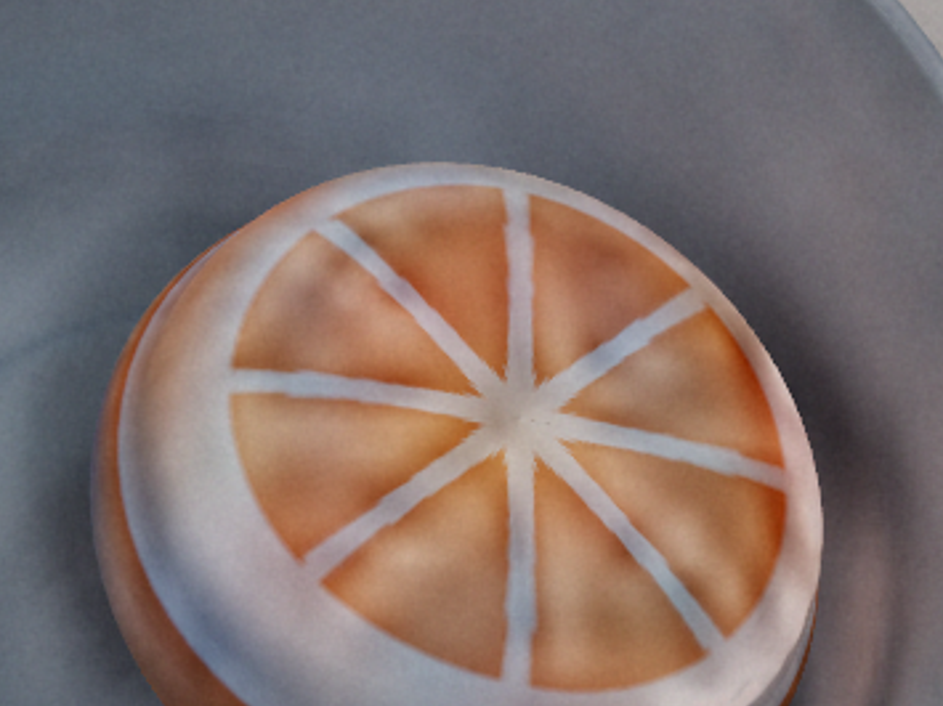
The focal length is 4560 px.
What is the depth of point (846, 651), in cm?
36.5
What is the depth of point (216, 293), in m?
0.346
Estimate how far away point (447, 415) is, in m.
0.341
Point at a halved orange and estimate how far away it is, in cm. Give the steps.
Pixel: (341, 513)
Edges: (90, 464), (814, 464)
Size in pixels = 814 − 90 = 724 px
Real size ≈ 5.5 cm
Distance from the camera = focal length × real size ÷ size in pixels = 4560 × 5.5 ÷ 724 = 34.6 cm
